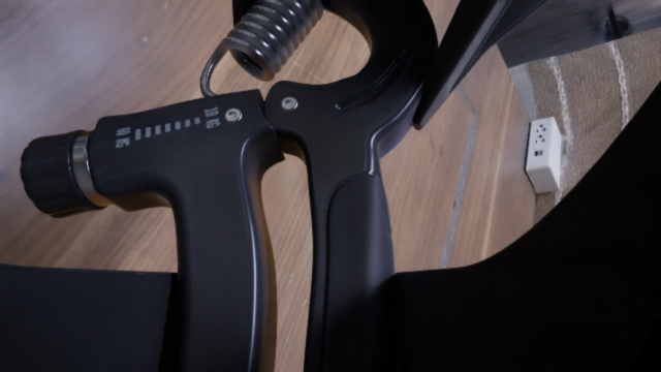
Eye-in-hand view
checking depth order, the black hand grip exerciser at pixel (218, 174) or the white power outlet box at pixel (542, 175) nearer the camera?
black hand grip exerciser
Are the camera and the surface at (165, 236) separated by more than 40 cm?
no
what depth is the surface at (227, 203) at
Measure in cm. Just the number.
9.7
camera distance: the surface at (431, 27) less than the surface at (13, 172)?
yes
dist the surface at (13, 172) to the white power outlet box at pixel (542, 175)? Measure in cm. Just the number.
81.9
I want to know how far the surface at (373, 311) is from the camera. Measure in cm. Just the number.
8.6
